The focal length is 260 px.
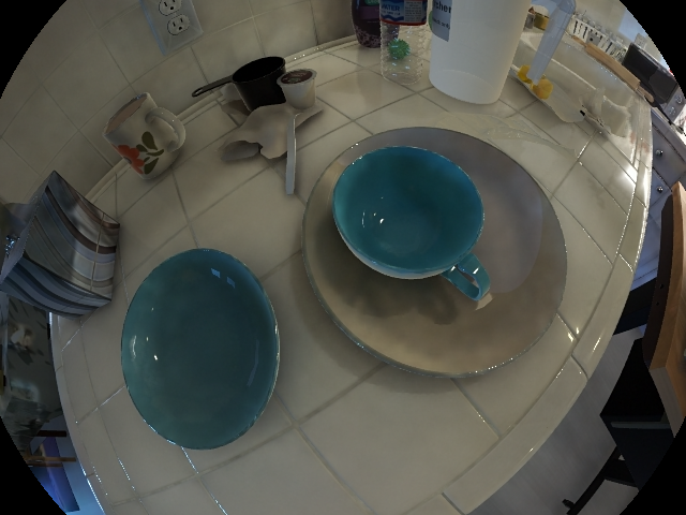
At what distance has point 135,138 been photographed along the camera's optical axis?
22.7 centimetres

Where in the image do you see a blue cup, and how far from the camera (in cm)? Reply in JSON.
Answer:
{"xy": [385, 221], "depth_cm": 21.0}

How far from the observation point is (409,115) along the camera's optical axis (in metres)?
0.282

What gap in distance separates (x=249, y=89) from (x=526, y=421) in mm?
447

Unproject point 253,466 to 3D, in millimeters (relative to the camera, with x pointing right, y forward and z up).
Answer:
(-69, 148, -161)

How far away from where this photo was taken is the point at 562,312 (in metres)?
0.170

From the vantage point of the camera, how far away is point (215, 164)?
0.917 feet

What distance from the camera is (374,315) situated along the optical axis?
0.179 meters

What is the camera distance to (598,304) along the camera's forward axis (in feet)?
0.544

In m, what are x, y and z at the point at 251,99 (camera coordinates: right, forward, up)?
(-0.120, 0.283, 0.207)

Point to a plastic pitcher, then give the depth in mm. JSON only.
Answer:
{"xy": [464, 37], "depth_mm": 205}

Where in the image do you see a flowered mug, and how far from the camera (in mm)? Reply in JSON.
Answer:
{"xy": [150, 155], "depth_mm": 259}

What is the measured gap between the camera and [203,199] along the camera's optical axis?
0.258m

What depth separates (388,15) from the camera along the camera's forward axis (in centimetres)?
21.9

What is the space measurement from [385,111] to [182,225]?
0.276m

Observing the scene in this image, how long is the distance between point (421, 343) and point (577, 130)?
0.433m

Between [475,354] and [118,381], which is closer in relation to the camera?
[475,354]

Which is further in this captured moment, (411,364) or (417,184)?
(417,184)

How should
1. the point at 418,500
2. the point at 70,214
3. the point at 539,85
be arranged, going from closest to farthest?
the point at 418,500 → the point at 70,214 → the point at 539,85

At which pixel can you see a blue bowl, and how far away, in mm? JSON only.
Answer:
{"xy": [195, 332], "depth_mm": 188}

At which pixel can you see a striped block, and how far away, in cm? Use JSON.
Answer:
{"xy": [49, 253], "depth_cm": 13.6}

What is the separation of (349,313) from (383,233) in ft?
0.238

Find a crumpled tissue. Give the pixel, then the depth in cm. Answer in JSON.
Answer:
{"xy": [270, 136], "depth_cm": 26.4}
